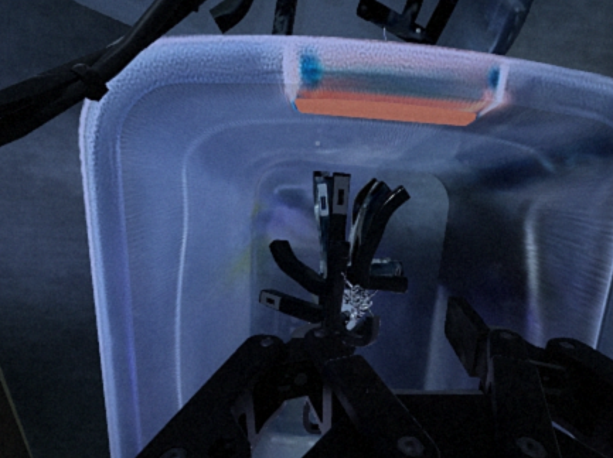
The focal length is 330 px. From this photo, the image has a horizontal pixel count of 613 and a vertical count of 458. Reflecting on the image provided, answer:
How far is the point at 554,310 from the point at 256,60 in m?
0.218

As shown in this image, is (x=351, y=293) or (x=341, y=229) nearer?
(x=351, y=293)

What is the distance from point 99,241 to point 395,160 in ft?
0.766

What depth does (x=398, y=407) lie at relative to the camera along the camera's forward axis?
7.1 centimetres

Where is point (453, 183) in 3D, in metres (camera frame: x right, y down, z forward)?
(0.150, -0.044, 0.326)

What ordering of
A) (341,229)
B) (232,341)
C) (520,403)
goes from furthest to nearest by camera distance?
(232,341), (341,229), (520,403)

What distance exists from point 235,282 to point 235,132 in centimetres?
15.8

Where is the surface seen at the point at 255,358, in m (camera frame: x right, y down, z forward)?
(-0.015, 0.041, 0.101)

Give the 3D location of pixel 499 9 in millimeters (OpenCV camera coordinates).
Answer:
(190, -210, 331)

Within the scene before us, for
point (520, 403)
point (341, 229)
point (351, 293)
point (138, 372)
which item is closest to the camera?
point (520, 403)

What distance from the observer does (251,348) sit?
0.351 ft

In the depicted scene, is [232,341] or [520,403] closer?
[520,403]

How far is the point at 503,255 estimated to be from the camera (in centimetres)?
25.0

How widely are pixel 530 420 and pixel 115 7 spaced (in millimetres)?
428

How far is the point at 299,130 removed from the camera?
0.740 feet

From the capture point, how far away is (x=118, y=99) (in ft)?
0.516

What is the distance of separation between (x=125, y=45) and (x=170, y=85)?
49 millimetres

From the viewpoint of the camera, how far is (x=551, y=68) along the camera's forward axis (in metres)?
0.145

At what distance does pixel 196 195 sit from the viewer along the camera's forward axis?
0.230 m

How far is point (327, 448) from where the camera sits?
0.225 feet

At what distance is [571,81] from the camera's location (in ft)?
0.475

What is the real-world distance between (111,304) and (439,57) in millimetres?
189

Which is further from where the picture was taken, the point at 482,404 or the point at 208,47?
the point at 208,47
